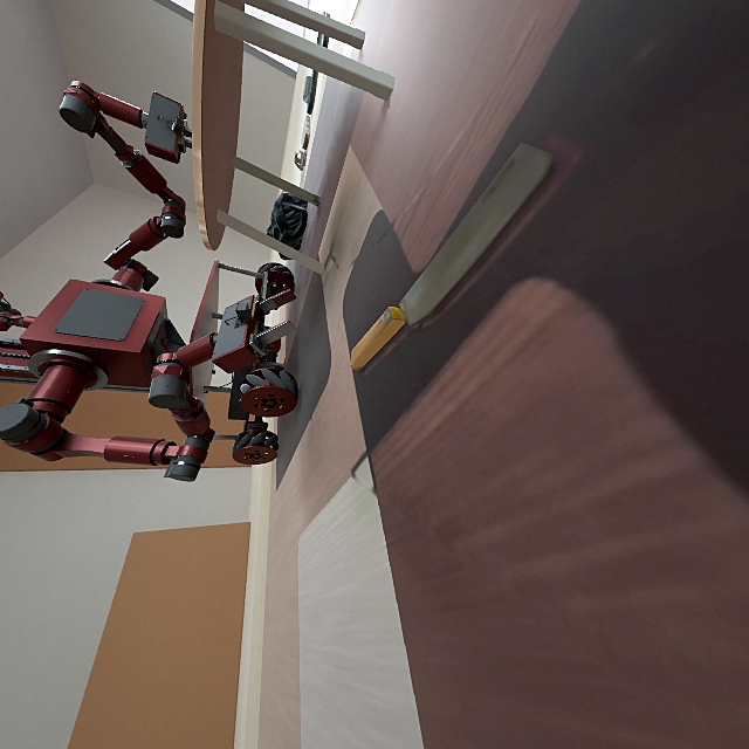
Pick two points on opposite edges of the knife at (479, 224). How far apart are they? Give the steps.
Real size ≈ 29.8 cm
Endpoints: (369, 360), (541, 149)
Size in the image = √((541 − 369)² + (360 − 149)²) = 272 px
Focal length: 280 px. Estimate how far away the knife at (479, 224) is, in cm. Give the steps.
Depth = focal length × real size / size in the image = 280 × 29.8 / 272 = 30.7 cm
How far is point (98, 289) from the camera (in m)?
0.99
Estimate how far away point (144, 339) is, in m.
0.93
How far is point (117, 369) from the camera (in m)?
0.93
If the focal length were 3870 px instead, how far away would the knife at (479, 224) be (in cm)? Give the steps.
Depth = focal length × real size / size in the image = 3870 × 29.8 / 272 = 424.0 cm
